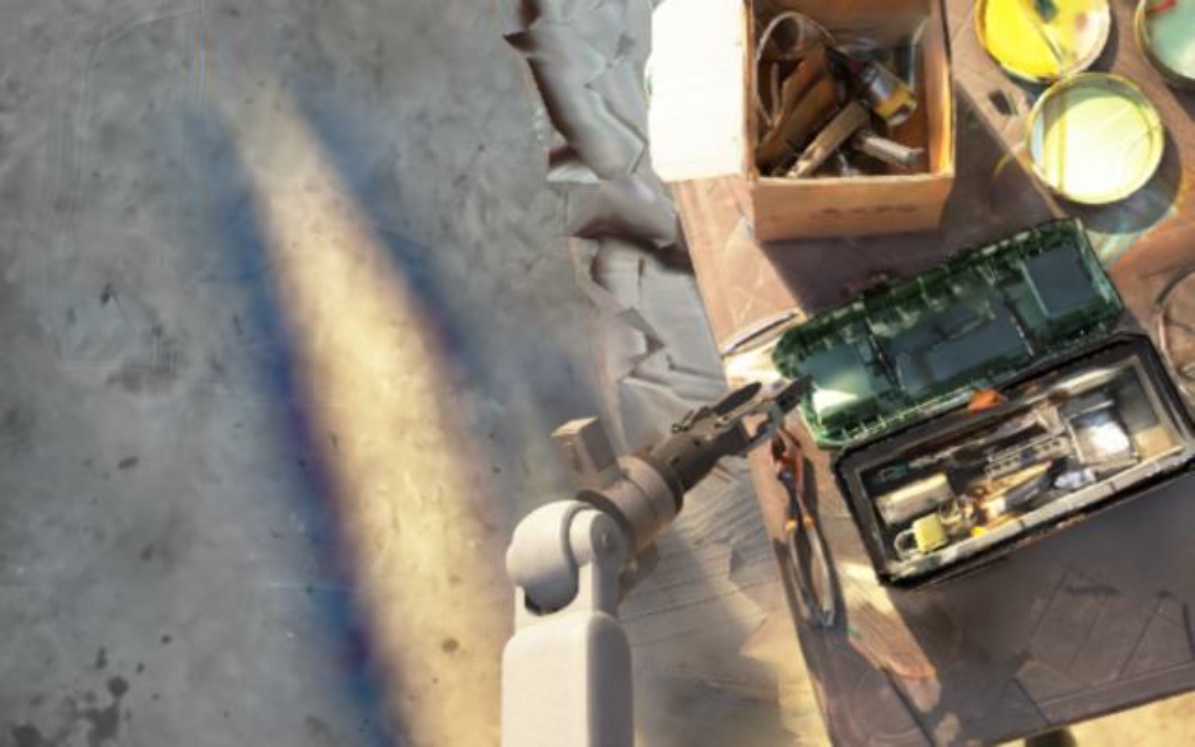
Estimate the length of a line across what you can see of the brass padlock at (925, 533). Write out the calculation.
True size ≈ 4.6 cm
Endpoints: (897, 548), (942, 526)
Size in pixels = √((942 − 897)² + (548 − 526)²) = 50 px
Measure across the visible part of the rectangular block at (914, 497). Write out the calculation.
True size ≈ 7.3 cm
Endpoints: (881, 511), (953, 481)
Size in pixels = √((953 − 881)² + (511 − 481)²) = 78 px
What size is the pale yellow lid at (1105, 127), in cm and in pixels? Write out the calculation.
True size ≈ 13.3 cm
Endpoints: (1047, 186), (1142, 91)
Size in pixels = √((1142 − 1047)² + (186 − 91)²) = 134 px
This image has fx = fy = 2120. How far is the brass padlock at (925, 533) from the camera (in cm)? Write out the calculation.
Depth = focal length × true size / size in pixels = 2120 × 4.6 / 50 = 195.0 cm
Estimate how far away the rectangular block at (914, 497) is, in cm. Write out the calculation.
Depth = focal length × true size / size in pixels = 2120 × 7.3 / 78 = 198.4 cm
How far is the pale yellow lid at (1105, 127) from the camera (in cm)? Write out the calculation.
Depth = focal length × true size / size in pixels = 2120 × 13.3 / 134 = 210.4 cm
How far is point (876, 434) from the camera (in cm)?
195.3
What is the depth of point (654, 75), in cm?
197.8
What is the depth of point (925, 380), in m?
1.983
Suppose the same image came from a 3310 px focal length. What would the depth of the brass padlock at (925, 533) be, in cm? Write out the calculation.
Depth = focal length × true size / size in pixels = 3310 × 4.6 / 50 = 304.5 cm
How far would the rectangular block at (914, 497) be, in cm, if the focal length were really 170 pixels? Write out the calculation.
Depth = focal length × true size / size in pixels = 170 × 7.3 / 78 = 15.9 cm
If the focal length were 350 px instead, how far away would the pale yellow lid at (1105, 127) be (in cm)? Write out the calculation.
Depth = focal length × true size / size in pixels = 350 × 13.3 / 134 = 34.7 cm
